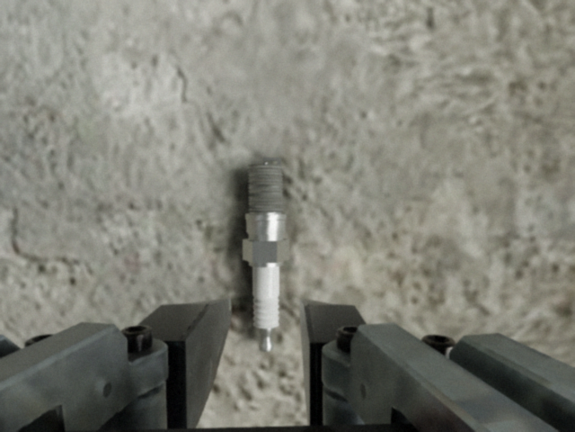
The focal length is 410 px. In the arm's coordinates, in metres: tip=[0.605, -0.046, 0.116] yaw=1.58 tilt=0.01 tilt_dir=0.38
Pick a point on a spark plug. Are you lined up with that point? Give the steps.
Spark plug: pixel (270, 243)
Where the gripper would land: (268, 292)
Offset right in the picture ≈ 0.000 m
Offset up in the picture ≈ 0.019 m
Picture right, in the arm's axes = (cos(yaw), sin(yaw)) = (cos(1.58), sin(1.58)) = (-0.009, 1.000)
Picture up, in the arm's axes = (-sin(yaw), cos(yaw)) = (-1.000, -0.009)
Move = offset right × picture right + offset up × picture up = 0.000 × (-0.009, 1.000) + 0.019 × (-1.000, -0.009) = (-0.019, 0.000) m
Target = tip + move = (0.605, -0.046) + (-0.019, 0.000) = (0.586, -0.046) m
Distance to move = √((-0.019)² + 0.000²) = 0.019 m
Lined up (within 0.02 m)? 0.019 < 0.02, so yes
